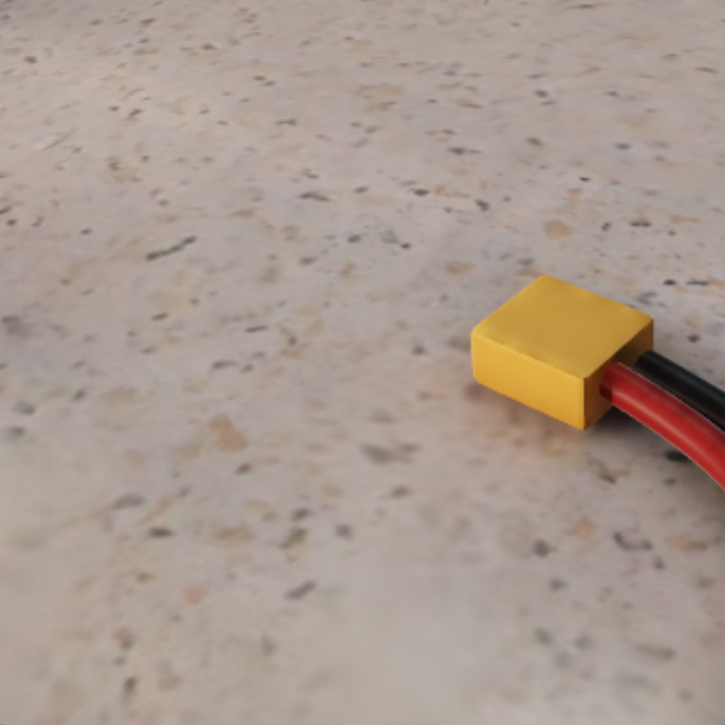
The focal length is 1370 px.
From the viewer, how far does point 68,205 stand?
0.732ft

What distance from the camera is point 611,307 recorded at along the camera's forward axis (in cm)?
17.0

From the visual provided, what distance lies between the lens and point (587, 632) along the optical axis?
5.55 inches

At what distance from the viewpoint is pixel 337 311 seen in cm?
19.2

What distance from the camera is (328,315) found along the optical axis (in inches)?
7.52

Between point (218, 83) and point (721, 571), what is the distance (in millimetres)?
146

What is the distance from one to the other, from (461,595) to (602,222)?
2.99 inches

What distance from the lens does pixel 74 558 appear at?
0.159 m

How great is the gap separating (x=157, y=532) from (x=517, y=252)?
0.069 m

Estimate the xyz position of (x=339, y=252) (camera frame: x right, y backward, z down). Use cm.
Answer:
(-0.3, -20.3, -1.6)

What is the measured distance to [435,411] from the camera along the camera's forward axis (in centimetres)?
17.2

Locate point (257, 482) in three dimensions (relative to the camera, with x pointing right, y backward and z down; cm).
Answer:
(-1.2, -16.6, 1.4)

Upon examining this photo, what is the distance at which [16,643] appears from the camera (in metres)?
0.151

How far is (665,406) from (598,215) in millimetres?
56

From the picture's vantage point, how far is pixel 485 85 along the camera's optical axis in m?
0.242

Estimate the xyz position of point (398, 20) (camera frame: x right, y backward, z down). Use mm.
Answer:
(7, -268, -68)
